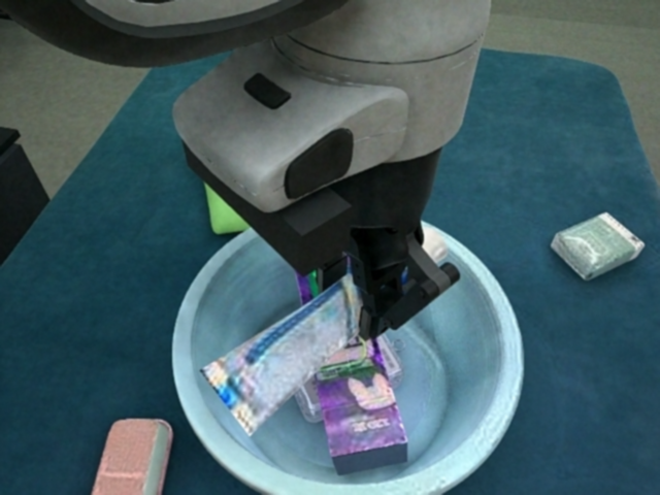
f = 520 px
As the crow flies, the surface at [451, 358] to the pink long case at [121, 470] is 0.278 metres.
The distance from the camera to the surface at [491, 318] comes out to 0.406 metres.
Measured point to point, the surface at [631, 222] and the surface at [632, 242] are 0.063 metres apart.
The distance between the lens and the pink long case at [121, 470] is 0.385 metres.
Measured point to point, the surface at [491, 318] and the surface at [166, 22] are 0.336 metres apart.
